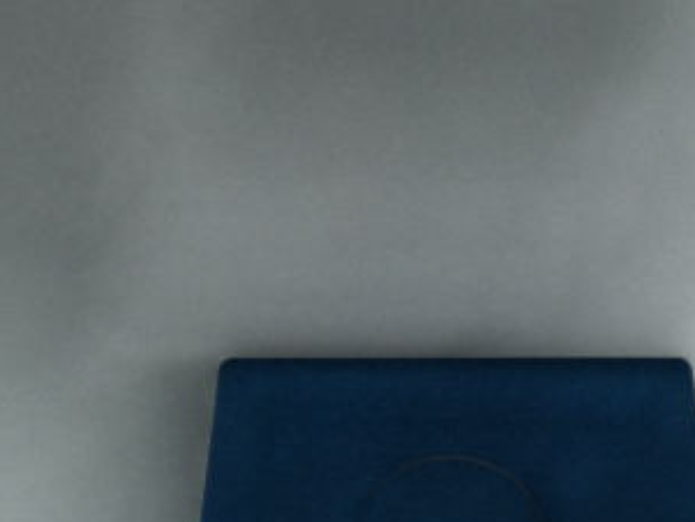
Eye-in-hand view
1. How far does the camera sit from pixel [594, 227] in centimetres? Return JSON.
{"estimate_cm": 16.9}
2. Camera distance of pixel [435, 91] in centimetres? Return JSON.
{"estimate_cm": 15.7}
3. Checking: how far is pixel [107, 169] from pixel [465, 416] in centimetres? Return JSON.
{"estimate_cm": 4.8}
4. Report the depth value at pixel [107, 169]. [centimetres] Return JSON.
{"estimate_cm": 16.7}
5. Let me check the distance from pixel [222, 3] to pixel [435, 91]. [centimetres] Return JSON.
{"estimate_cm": 2.2}
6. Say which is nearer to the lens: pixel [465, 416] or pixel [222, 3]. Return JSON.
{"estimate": "pixel [222, 3]"}
